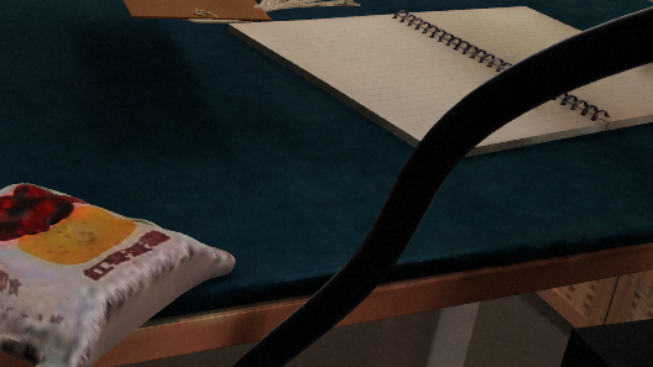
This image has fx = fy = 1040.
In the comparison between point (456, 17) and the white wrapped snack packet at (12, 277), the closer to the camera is the white wrapped snack packet at (12, 277).
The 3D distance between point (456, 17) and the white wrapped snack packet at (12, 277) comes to 53 cm.
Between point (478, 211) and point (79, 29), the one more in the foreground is point (478, 211).
